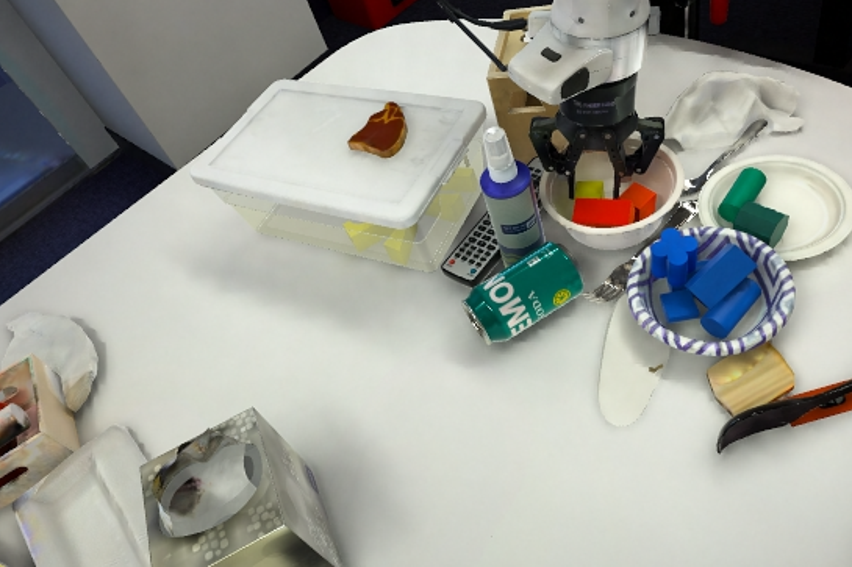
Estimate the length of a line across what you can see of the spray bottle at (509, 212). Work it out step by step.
Real size: about 5.0 cm
Edges: (490, 218), (537, 204)
Apparent size = sqrt((537 - 490)^2 + (218 - 204)^2) = 49 px
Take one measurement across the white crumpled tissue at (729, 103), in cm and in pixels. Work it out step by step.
Real size: about 8.5 cm
Edges: (724, 70), (736, 140)
Apparent size = sqrt((736 - 724)^2 + (140 - 70)^2) = 71 px
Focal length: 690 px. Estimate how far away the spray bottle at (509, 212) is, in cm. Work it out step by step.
Distance = focal length * real size / apparent size = 690 * 5.0 / 49 = 70.4 cm
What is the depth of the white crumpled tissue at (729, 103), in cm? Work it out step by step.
Distance = focal length * real size / apparent size = 690 * 8.5 / 71 = 82.6 cm
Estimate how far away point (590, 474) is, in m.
0.61
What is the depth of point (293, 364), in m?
0.78
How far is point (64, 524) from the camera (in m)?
0.70
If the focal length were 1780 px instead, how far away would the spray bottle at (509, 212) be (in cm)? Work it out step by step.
Distance = focal length * real size / apparent size = 1780 * 5.0 / 49 = 181.6 cm
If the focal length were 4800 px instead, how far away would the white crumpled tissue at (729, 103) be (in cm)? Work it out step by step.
Distance = focal length * real size / apparent size = 4800 * 8.5 / 71 = 574.6 cm
